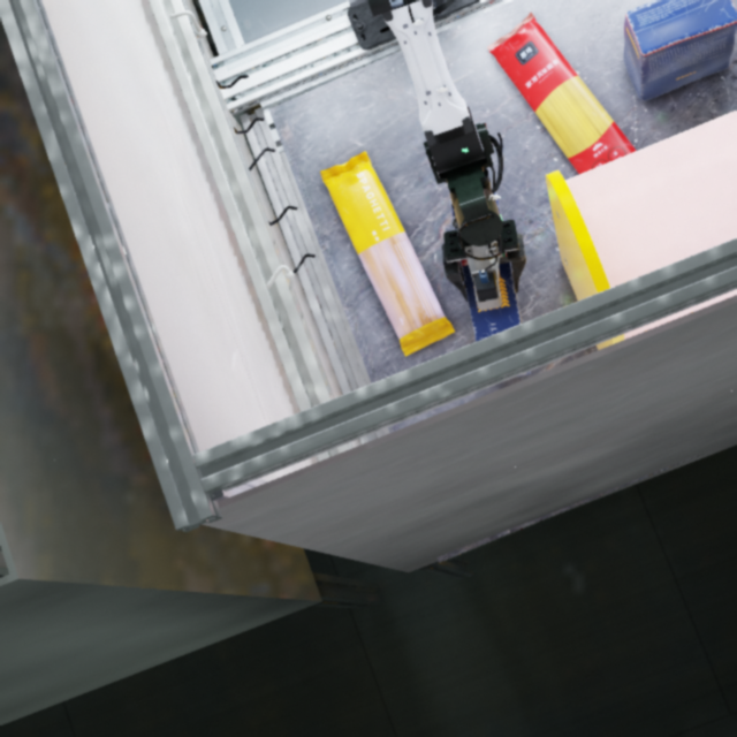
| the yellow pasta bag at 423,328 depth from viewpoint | 2.3 m |
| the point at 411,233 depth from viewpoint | 2.4 m |
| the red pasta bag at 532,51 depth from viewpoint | 2.4 m |
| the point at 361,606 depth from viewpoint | 2.9 m |
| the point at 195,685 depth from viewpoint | 3.1 m |
